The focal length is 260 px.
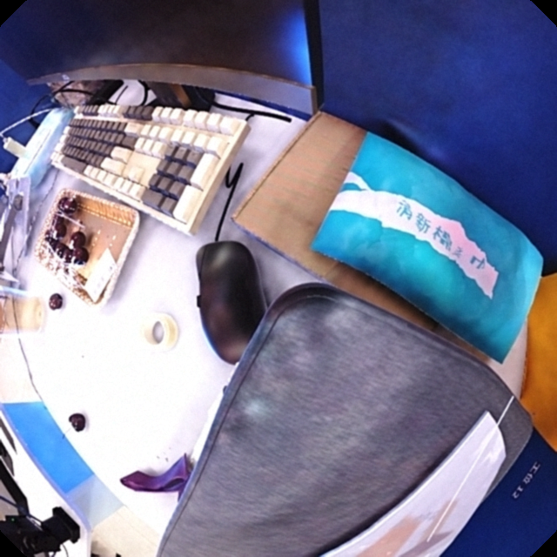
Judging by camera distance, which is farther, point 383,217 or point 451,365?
point 383,217

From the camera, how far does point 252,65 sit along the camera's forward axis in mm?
79

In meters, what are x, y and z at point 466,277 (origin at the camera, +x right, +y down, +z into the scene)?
(0.139, -0.001, 0.156)

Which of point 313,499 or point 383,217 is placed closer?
point 313,499

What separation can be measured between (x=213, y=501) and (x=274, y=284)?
0.201 metres

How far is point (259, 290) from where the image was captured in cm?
23.9

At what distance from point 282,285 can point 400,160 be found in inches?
6.22

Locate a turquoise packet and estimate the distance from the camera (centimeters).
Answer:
(412, 206), 16.9 centimeters

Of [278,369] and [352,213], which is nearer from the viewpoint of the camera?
[278,369]

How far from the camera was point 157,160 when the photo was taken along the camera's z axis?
26.3 cm

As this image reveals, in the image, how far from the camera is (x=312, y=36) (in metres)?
0.056

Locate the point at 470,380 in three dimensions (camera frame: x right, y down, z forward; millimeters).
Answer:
(114, 61, 115)

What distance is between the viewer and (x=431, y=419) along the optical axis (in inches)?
4.56

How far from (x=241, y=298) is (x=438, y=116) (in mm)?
236

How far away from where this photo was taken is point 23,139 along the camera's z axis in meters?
0.395

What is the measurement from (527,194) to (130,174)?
0.427 meters

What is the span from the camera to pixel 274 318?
0.129 m

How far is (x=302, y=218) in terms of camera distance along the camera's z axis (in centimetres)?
23.2
